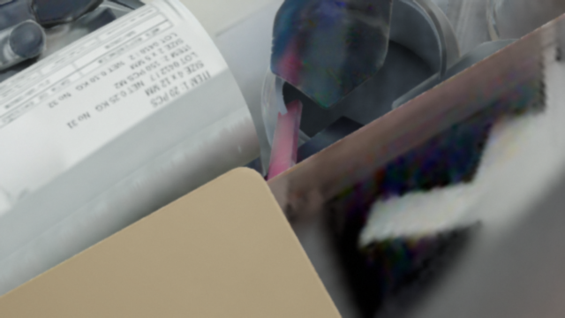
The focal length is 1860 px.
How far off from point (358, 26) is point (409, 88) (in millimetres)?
87

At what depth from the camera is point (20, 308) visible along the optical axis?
0.476 m

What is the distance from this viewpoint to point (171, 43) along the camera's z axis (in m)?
0.588

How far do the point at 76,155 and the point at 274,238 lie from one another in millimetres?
118

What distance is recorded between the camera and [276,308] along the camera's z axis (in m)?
0.473

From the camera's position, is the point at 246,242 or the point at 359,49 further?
the point at 359,49

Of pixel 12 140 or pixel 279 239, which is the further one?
pixel 12 140

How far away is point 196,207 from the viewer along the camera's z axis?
47.7 cm

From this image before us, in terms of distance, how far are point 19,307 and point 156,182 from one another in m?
0.115

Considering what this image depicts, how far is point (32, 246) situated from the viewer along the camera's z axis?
57.3 cm

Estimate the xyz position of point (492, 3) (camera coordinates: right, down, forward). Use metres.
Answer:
(0.077, -0.057, 0.685)

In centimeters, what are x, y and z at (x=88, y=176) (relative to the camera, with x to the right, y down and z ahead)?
(-6.0, 0.5, 57.4)

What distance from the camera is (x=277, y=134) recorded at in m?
0.609

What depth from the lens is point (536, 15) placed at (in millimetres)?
614

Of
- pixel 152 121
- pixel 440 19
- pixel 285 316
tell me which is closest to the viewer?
pixel 285 316

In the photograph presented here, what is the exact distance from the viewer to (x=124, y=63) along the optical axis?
1.924 ft

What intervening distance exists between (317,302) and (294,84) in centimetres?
15.5

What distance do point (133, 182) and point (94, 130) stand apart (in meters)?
0.020

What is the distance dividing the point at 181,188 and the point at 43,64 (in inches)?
2.39

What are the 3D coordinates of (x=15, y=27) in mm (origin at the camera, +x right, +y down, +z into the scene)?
(-91, -45, 633)

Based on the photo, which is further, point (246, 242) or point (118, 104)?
point (118, 104)

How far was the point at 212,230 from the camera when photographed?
1.563 ft

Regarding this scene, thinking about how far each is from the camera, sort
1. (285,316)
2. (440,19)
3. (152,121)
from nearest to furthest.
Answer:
1. (285,316)
2. (152,121)
3. (440,19)
